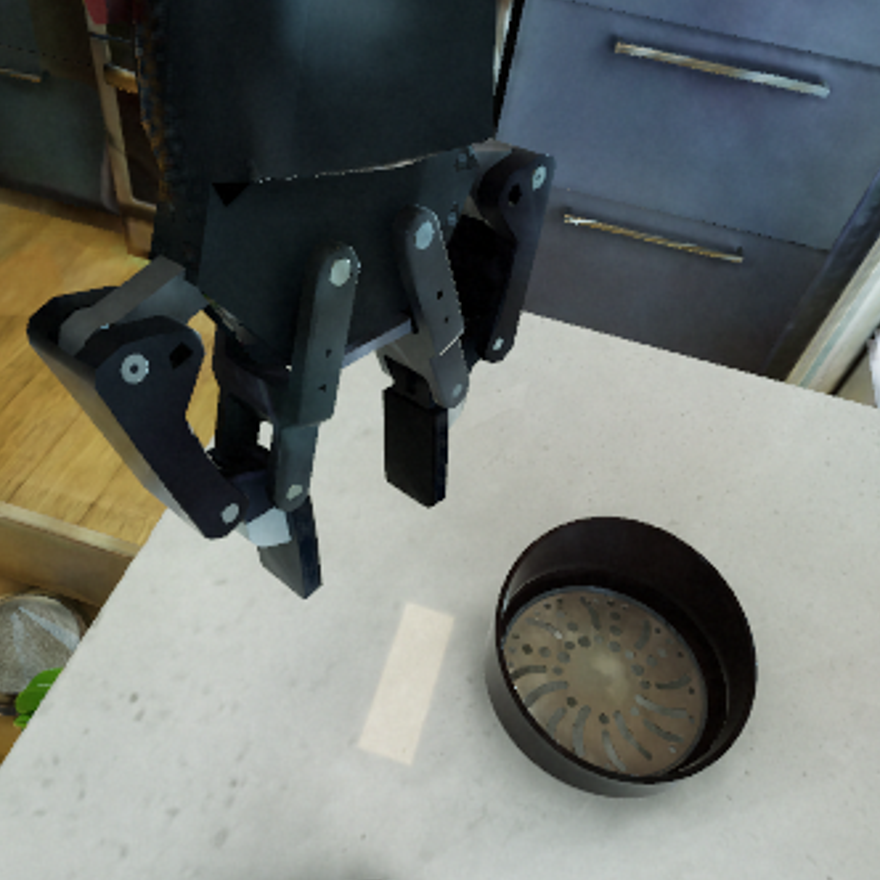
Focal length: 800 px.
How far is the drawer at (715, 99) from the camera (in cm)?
129.5
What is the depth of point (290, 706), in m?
0.26
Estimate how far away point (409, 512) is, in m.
0.32
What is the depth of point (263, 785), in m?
0.24
